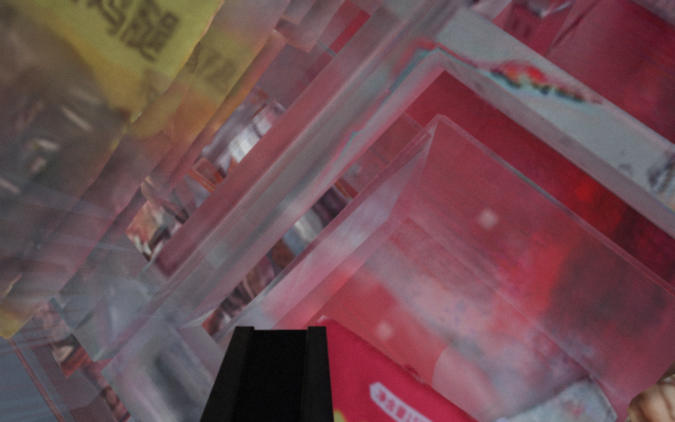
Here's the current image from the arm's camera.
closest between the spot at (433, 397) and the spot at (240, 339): The spot at (240, 339).
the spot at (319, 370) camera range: 0.093 meters.
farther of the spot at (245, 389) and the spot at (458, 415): The spot at (458, 415).
